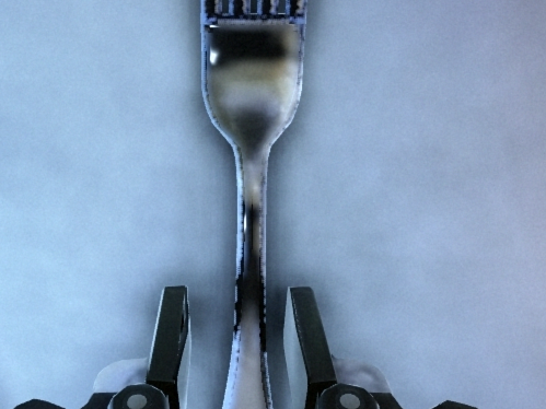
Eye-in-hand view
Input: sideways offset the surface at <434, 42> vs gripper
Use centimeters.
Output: 5.0 right
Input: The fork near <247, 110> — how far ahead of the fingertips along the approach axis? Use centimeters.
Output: 1.3
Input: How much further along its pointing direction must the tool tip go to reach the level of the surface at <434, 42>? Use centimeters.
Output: 2.2
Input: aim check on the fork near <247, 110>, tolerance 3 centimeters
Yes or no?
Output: no
